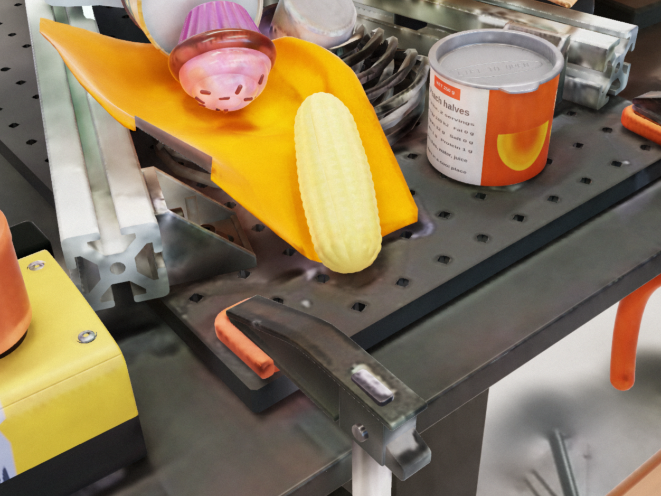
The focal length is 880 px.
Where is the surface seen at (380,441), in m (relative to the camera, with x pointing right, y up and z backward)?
(0.017, -0.065, -0.297)

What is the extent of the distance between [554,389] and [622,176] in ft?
3.116

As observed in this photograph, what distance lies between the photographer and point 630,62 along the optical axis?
1.926 feet

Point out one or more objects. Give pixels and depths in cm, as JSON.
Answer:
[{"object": "yellow corn", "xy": [328, 151], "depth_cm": 39.1}, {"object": "black cable coil", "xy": [389, 74], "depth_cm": 49.5}, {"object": "clamp", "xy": [377, 442], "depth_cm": 29.9}, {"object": "cupcake", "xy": [206, 69], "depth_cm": 40.7}]

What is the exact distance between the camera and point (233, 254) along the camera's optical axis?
0.393m

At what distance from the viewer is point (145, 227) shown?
1.192 ft

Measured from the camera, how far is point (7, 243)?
0.919 feet

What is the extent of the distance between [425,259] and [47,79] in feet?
0.738

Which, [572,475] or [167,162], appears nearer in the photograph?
[167,162]

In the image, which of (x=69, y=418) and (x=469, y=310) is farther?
(x=469, y=310)

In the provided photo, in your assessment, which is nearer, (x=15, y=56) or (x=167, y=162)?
(x=167, y=162)

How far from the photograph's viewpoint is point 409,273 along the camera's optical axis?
395mm

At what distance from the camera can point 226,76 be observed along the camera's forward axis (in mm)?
408

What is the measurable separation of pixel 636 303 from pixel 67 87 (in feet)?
1.177

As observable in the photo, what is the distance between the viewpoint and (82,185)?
15.17 inches

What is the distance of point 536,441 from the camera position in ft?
4.174

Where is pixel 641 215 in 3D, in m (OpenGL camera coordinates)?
(0.158, 0.017, -0.449)

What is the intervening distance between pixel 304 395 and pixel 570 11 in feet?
0.993
